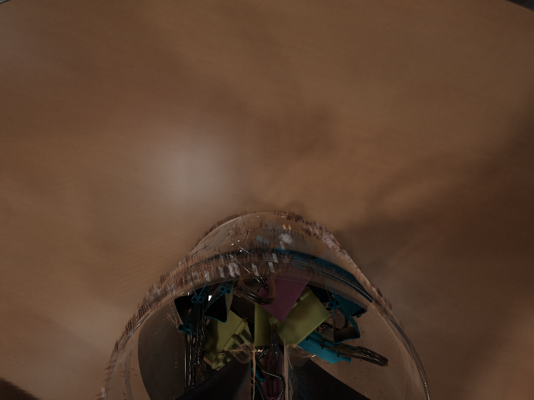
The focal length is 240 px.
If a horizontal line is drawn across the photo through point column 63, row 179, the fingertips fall below it.
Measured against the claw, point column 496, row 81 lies right.
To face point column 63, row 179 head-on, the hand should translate 11 centimeters left and 7 centimeters up.
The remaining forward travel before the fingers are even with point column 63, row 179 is 4 centimeters.
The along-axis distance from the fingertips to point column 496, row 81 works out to 3 centimeters.
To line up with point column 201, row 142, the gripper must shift left.
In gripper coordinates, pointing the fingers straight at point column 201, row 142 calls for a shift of 4 centimeters left and 9 centimeters up.
